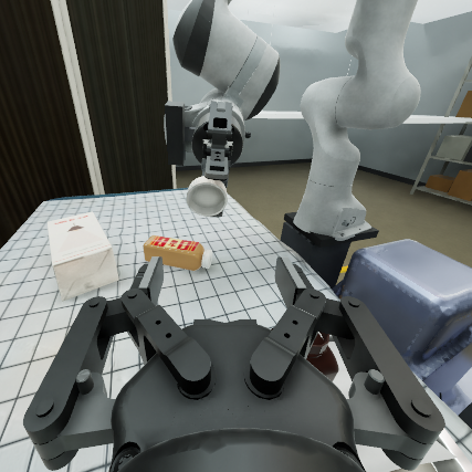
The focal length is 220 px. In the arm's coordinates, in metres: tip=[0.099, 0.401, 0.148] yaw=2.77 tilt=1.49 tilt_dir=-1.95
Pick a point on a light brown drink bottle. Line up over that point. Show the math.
Light brown drink bottle: pixel (172, 250)
Going straight down, the gripper lands at: (211, 410)
Offset right in the image ≈ -0.084 m
Offset up in the image ≈ 0.272 m
Image right, in the arm's axes = (cos(yaw), sin(yaw)) = (cos(2.77), sin(2.77)) = (-0.932, 0.363)
Image up, in the arm's axes = (-sin(yaw), cos(yaw)) = (-0.363, -0.932)
Move = offset right * image right + offset up * image up = -0.084 * (-0.932, 0.363) + 0.272 * (-0.363, -0.932) = (-0.020, -0.284) m
Goal = tip + move = (0.099, 0.401) + (-0.020, -0.284) = (0.079, 0.117) m
Length of the move = sqrt((-0.020)^2 + (-0.284)^2) = 0.285 m
Lined up before the move (within 0.02 m)? 0.285 >= 0.02, so no
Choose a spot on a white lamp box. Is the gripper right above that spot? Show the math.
White lamp box: pixel (74, 265)
Going straight down, the gripper lands at: (211, 410)
Offset right in the image ≈ -0.251 m
Offset up in the image ≈ 0.187 m
Image right, in the arm's axes = (cos(yaw), sin(yaw)) = (cos(2.77), sin(2.77)) = (-0.932, 0.363)
Image up, in the arm's axes = (-sin(yaw), cos(yaw)) = (-0.363, -0.932)
Move = offset right * image right + offset up * image up = -0.251 * (-0.932, 0.363) + 0.187 * (-0.363, -0.932) = (0.166, -0.265) m
Goal = tip + move = (0.099, 0.401) + (0.166, -0.265) = (0.265, 0.136) m
Length of the move = sqrt(0.166^2 + (-0.265)^2) = 0.313 m
Lined up (within 0.02 m)? 0.313 >= 0.02, so no
